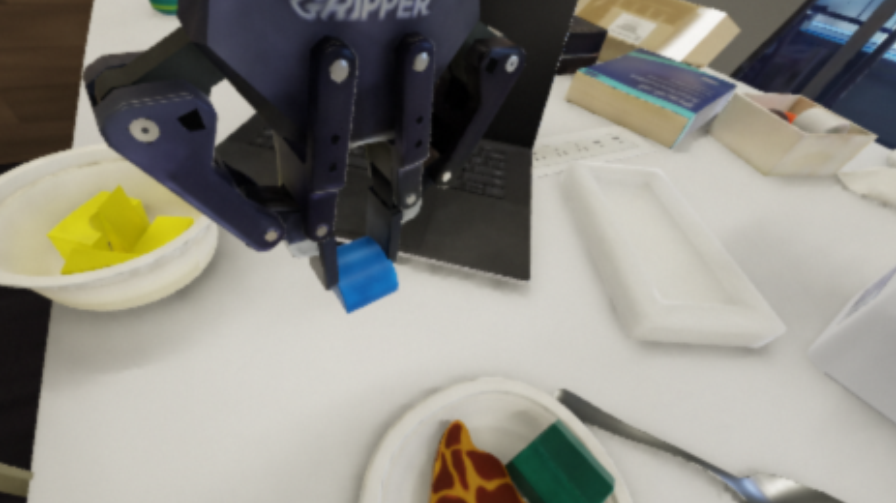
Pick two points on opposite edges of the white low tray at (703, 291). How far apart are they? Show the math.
Actual size ≈ 23.0 cm
Edge pixels: (573, 160), (717, 344)
Size in the image = √((717 - 573)² + (344 - 160)²) = 234 px
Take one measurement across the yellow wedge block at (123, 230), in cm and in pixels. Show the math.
Actual size ≈ 4.1 cm
Edge pixels: (105, 199), (134, 247)
Size in the image = √((134 - 105)² + (247 - 199)²) = 56 px
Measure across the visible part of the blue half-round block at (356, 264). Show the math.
Actual size ≈ 3.2 cm
Edge pixels: (347, 244), (374, 301)
Size in the image = √((374 - 347)² + (301 - 244)²) = 63 px
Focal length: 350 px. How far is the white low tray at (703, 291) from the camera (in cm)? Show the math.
Distance from the camera = focal length × actual size / size in the image = 350 × 23.0 / 234 = 34.4 cm
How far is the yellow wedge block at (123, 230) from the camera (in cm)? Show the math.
Distance from the camera = focal length × actual size / size in the image = 350 × 4.1 / 56 = 25.6 cm
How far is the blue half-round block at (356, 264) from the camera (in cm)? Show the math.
Distance from the camera = focal length × actual size / size in the image = 350 × 3.2 / 63 = 17.8 cm
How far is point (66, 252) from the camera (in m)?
0.26
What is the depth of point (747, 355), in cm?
28.7
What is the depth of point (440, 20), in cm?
10.2
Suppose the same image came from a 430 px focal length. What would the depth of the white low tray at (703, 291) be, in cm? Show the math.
Distance from the camera = focal length × actual size / size in the image = 430 × 23.0 / 234 = 42.3 cm
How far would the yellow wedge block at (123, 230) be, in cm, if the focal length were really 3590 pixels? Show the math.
Distance from the camera = focal length × actual size / size in the image = 3590 × 4.1 / 56 = 262.8 cm
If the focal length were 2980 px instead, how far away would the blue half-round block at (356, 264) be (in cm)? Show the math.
Distance from the camera = focal length × actual size / size in the image = 2980 × 3.2 / 63 = 151.4 cm
